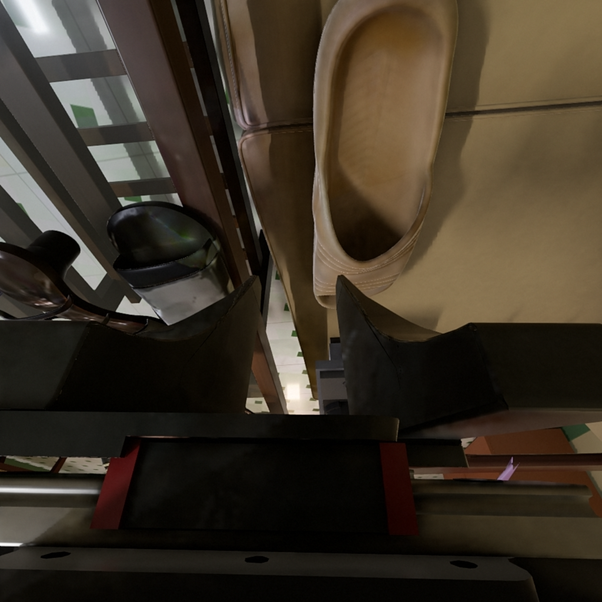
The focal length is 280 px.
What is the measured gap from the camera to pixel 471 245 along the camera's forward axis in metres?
0.35

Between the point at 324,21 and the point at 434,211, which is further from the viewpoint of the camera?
the point at 434,211

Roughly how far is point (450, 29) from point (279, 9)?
0.383ft

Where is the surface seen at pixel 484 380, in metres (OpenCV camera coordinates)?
(0.021, 0.009, 0.033)

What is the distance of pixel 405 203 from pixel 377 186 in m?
0.03

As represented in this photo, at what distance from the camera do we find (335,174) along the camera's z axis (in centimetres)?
24.8

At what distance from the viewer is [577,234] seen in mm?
338

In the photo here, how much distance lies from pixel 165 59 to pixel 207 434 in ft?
0.63

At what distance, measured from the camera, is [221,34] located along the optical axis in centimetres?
21.7

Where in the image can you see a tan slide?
[365,137]

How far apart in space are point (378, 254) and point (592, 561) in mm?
313

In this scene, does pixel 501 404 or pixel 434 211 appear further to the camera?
pixel 434 211

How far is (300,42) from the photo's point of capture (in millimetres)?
212

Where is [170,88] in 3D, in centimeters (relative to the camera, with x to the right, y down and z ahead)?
(-7.2, -11.7, 15.6)

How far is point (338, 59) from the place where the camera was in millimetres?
183

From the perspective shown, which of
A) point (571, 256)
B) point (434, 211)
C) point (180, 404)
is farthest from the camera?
point (571, 256)

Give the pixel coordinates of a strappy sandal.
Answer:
[141,237]

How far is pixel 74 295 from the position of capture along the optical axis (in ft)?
0.71

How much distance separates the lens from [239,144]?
0.27 meters
